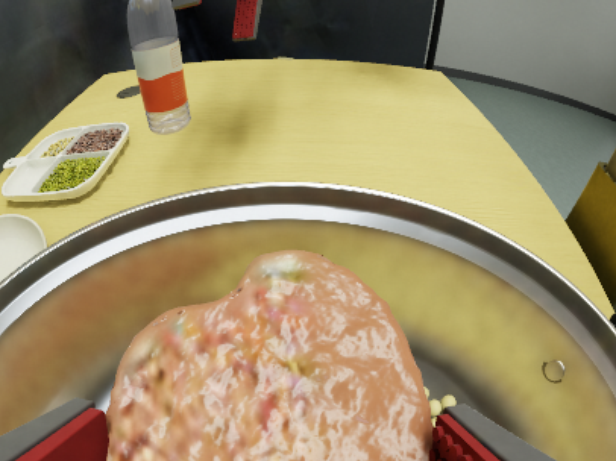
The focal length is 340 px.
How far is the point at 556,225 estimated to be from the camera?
0.33m

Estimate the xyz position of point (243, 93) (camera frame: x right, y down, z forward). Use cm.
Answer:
(-10.4, -22.8, 52.1)

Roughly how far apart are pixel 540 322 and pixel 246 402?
0.378 ft

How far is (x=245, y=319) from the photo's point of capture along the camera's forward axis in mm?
73

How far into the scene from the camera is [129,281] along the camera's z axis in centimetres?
12.6

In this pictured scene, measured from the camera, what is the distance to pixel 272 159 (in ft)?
1.25

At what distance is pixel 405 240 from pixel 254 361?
8.6 cm

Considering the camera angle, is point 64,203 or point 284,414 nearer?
point 284,414

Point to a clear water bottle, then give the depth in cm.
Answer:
(158, 56), 33.8 cm

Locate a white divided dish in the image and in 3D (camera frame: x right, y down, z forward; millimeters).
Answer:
[20, 190], at (-377, -57, 331)

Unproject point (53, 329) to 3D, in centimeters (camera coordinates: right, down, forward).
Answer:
(-10.3, 4.0, 10.6)

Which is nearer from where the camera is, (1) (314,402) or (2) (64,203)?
(1) (314,402)

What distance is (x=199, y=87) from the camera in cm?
54.6

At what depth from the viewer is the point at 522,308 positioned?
0.11 meters

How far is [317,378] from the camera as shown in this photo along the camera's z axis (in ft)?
0.21

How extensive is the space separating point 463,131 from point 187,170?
0.40 metres

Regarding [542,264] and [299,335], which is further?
[542,264]

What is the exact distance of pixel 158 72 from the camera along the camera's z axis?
0.35 m

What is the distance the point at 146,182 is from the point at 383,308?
1.119 feet
